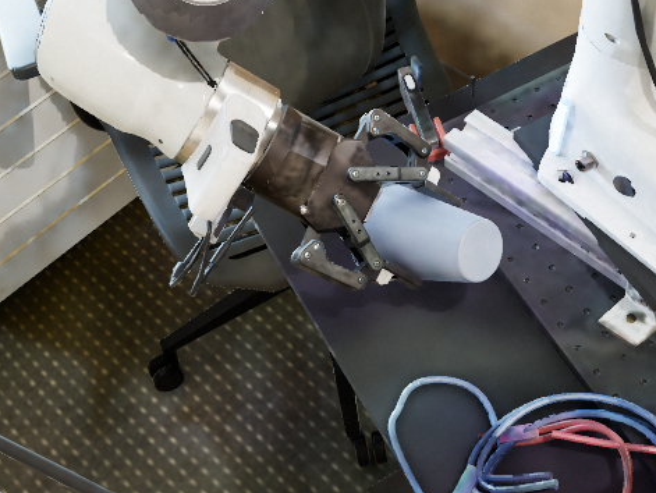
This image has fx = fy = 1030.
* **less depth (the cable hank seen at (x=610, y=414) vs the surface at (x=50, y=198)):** cable hank seen at (x=610, y=414)
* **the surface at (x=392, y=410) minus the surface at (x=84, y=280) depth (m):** -1.0
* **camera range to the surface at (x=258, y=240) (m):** 1.3
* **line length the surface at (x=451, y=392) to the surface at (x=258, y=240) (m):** 0.5
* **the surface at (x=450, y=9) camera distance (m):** 1.6
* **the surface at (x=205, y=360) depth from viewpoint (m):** 1.7
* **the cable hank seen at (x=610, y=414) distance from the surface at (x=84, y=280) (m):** 1.2
